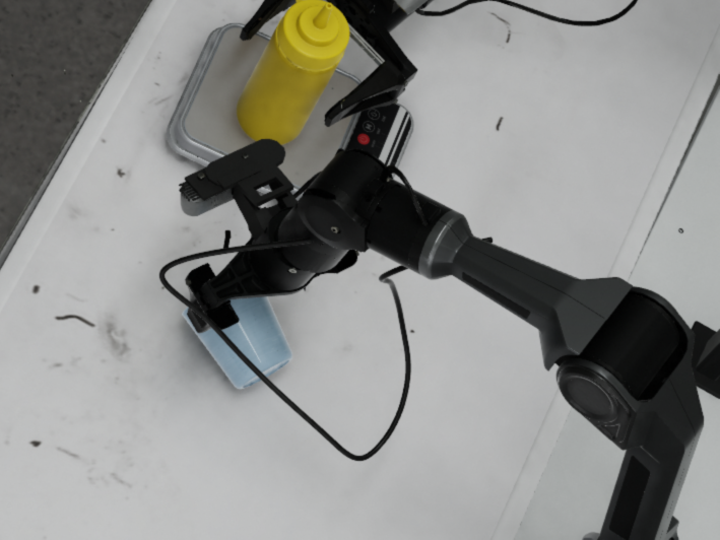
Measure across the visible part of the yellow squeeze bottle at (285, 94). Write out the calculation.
Actual size ≈ 6.2 cm
Endpoints: (251, 75), (312, 110)
Size in the image = √((312 − 251)² + (110 − 75)²) = 70 px
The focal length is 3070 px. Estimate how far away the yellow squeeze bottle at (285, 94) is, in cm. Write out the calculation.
Distance = focal length × actual size / size in the image = 3070 × 6.2 / 70 = 271.9 cm
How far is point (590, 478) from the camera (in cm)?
272.7
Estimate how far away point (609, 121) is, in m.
2.897
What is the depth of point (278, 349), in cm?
264.5
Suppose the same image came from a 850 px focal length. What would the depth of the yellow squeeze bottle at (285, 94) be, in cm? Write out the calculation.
Distance = focal length × actual size / size in the image = 850 × 6.2 / 70 = 75.3 cm
